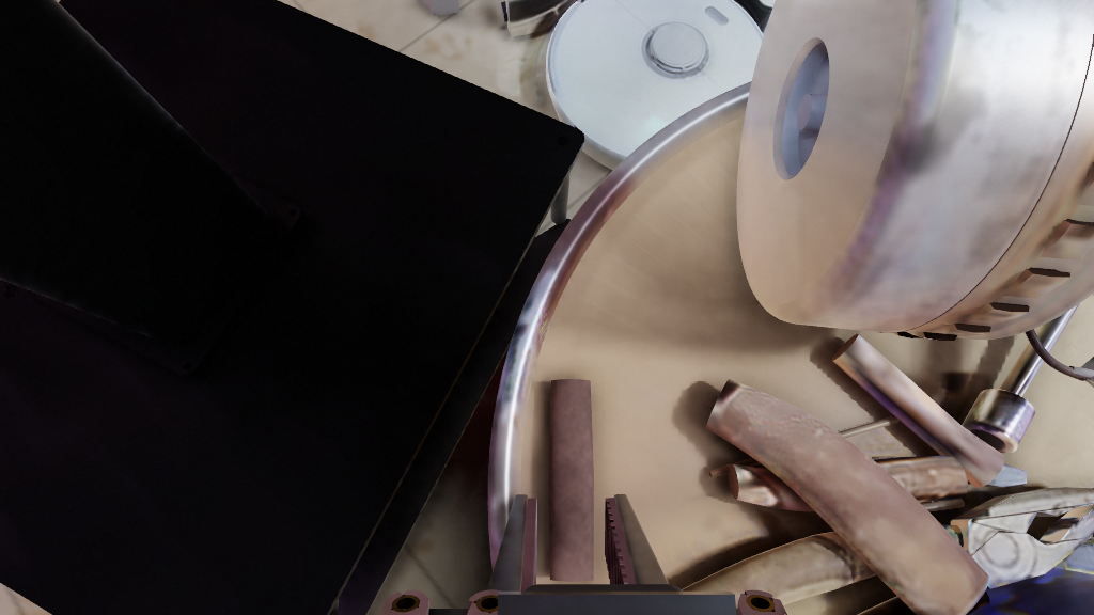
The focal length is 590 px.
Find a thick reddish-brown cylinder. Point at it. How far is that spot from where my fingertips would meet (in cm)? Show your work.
Where the fingertips would meet: pixel (571, 527), depth ≈ 19.3 cm
Thick reddish-brown cylinder: pixel (826, 487), depth ≈ 20.7 cm
Forward = object depth − fingertip depth = 20.7 − 19.3 = 1.4 cm
Right of the fingertips ≈ 9.0 cm
Down from the fingertips ≈ -0.9 cm
Straight-line distance = √(forward² + right² + down²) = √(1.4² + 9.0² + (-0.9)²) = 9.2 cm
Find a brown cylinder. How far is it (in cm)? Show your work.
Pixel: (576, 535)
Edge pixels: (571, 379), (571, 581)
Apparent span = 581 − 379 = 202 px
Actual span ≈ 7.4 cm
Distance from the camera = focal length × actual span ÷ apparent span = 590 × 7.4 ÷ 202 = 21.6 cm
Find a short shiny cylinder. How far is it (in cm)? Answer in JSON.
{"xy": [872, 363], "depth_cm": 23.7}
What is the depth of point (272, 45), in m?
0.606
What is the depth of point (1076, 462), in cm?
23.8
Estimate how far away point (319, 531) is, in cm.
46.9
